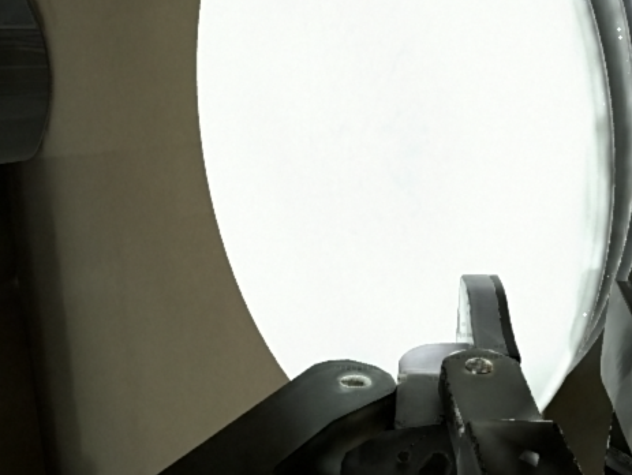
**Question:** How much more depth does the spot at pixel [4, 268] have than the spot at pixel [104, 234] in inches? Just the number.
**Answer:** 8.4

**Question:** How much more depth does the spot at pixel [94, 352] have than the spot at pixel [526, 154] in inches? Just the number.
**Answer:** 17.7

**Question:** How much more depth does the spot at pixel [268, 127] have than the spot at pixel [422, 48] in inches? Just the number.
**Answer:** 3.2

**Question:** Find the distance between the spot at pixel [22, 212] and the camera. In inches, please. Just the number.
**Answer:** 29.5

